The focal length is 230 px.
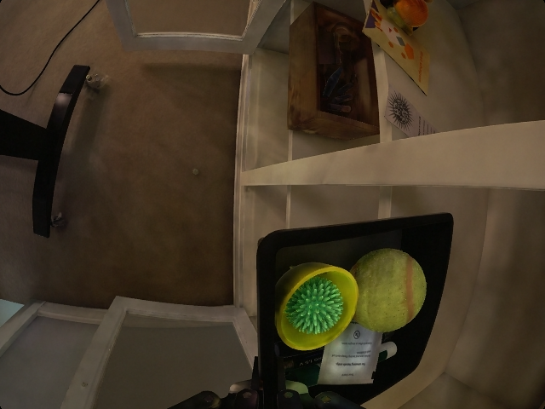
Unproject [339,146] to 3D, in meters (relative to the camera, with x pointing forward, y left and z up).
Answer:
(0.555, -0.167, 0.143)

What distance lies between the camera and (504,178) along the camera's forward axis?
0.103 meters

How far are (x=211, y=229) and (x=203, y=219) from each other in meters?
0.049

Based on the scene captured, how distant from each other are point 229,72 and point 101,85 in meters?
0.515

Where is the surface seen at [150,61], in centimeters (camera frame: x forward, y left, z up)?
(70.7, 47.7, 55.7)

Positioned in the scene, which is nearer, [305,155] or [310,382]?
[310,382]

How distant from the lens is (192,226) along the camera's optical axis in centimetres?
83.0

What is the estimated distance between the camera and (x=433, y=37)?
0.285 meters

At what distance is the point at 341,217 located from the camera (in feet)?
1.871

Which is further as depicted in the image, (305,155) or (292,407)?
(305,155)

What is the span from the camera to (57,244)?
2.046ft

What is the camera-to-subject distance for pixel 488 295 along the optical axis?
14.27 inches

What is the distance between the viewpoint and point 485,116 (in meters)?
0.374

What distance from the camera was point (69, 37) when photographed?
21.32 inches

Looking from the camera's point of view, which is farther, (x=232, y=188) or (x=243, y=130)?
(x=232, y=188)

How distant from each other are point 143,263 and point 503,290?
3.646ft

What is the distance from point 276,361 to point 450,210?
1.151 feet
